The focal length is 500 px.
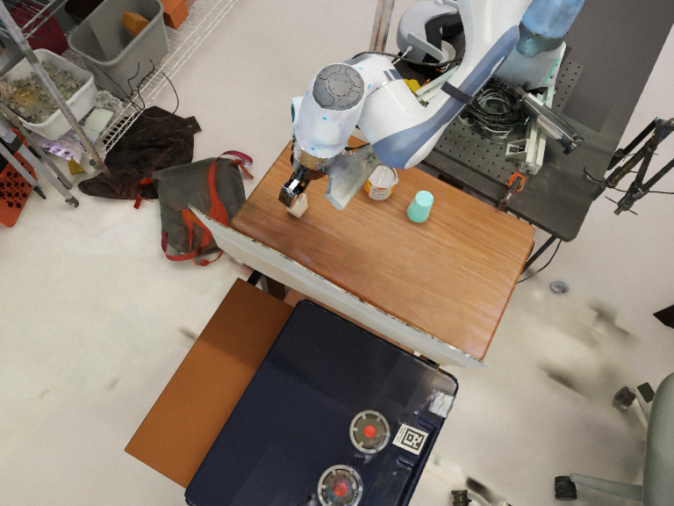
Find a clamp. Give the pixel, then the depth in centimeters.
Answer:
(517, 179), 114.0 centimeters

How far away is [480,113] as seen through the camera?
1189mm

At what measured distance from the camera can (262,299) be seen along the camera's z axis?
3.831ft

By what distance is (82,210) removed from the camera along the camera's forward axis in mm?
1890

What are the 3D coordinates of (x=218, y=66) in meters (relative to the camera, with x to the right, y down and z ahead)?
(-0.523, -0.826, 2.204)

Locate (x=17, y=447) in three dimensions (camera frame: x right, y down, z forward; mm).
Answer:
(-1001, 610, 1561)

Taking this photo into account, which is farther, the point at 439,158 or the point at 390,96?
the point at 439,158

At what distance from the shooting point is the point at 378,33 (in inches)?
45.83

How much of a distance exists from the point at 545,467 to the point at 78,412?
1541mm

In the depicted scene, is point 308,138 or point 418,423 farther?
point 418,423

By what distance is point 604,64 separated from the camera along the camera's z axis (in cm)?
135.1

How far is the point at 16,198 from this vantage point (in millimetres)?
1815

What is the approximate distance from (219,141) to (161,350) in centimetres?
87.4

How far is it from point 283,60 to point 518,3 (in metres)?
1.76

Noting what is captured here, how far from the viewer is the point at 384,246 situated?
1079 mm

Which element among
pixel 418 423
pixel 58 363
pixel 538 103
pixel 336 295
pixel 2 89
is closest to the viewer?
pixel 336 295

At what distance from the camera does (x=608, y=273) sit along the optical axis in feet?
6.36

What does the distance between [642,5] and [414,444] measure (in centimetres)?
140.8

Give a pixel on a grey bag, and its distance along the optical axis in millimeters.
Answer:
(221,186), 1861 millimeters
